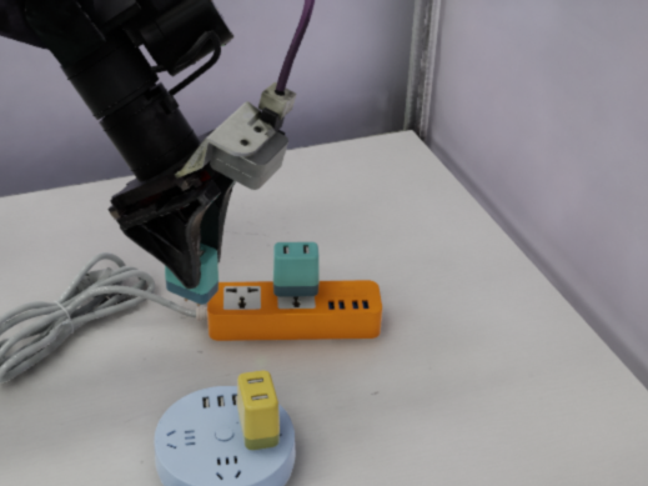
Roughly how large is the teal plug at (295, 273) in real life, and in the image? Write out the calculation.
Real size: about 5.0 cm
Edges: (295, 242), (295, 296)
Size in the image = 296 - 242 = 54 px
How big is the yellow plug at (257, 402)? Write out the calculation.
Real size: about 5.8 cm
Edges: (255, 371), (261, 448)
Size in the image = sqrt((261 - 255)^2 + (448 - 371)^2) = 77 px
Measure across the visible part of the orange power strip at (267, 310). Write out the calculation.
Real size: about 17.1 cm
Edges: (196, 311), (381, 309)
Size in the image = sqrt((381 - 196)^2 + (311 - 309)^2) = 185 px
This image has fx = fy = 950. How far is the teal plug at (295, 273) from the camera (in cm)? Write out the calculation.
Depth = focal length * real size / size in the image = 950 * 5.0 / 54 = 88.0 cm
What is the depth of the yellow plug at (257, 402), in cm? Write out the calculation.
Depth = focal length * real size / size in the image = 950 * 5.8 / 77 = 71.6 cm
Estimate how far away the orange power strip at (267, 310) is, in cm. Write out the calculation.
Depth = focal length * real size / size in the image = 950 * 17.1 / 185 = 87.8 cm
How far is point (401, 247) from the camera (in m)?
0.996
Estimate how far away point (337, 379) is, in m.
0.835
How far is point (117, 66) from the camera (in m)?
0.689
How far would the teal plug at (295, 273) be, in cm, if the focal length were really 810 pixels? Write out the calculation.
Depth = focal length * real size / size in the image = 810 * 5.0 / 54 = 75.0 cm
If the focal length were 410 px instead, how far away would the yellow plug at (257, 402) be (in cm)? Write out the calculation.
Depth = focal length * real size / size in the image = 410 * 5.8 / 77 = 30.9 cm
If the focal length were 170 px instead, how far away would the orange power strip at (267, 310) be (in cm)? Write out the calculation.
Depth = focal length * real size / size in the image = 170 * 17.1 / 185 = 15.7 cm
